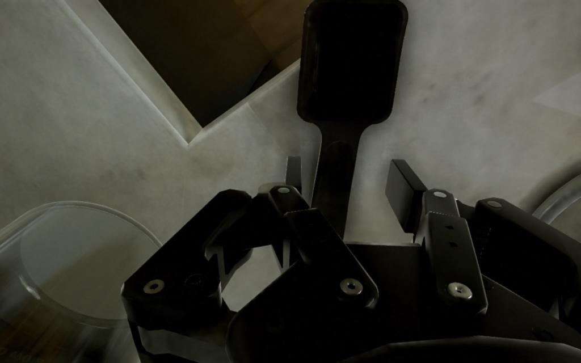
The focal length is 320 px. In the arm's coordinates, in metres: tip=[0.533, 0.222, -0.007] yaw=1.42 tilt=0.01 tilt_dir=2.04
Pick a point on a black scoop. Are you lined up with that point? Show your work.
Black scoop: at (333, 93)
Where the gripper would land: (341, 170)
Error right in the image ≈ -0.007 m
Error up in the image ≈ 0.039 m
Image right, in the arm's axes = (cos(yaw), sin(yaw)) = (cos(1.42), sin(1.42)) = (0.150, 0.989)
Image up, in the arm's axes = (-sin(yaw), cos(yaw)) = (-0.989, 0.150)
Move = error right * image right + error up * image up = -0.007 * (0.150, 0.989) + 0.039 * (-0.989, 0.150) = (-0.040, -0.001) m
New position = tip + move = (0.533, 0.222) + (-0.040, -0.001) = (0.493, 0.221) m
Length of the move = sqrt((-0.040)^2 + (-0.001)^2) = 0.040 m
Lined up (within 0.02 m)? 0.040 >= 0.02, so no
